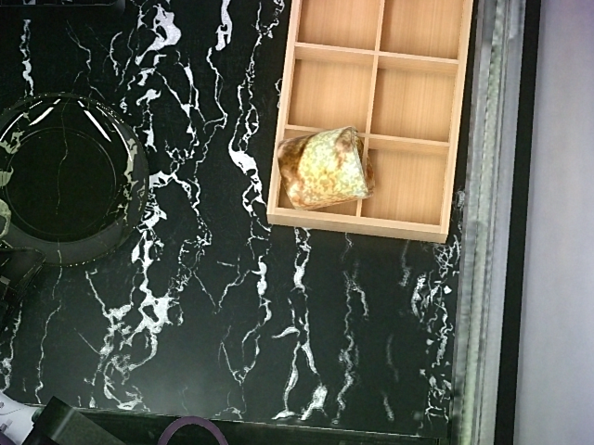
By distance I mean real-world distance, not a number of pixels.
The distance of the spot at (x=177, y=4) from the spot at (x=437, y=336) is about 38 centimeters.
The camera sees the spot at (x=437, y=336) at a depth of 209 centimeters.
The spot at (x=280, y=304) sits 210 centimeters from the camera.
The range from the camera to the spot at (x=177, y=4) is 214 centimeters.
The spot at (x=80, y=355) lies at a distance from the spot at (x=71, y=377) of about 2 centimeters.
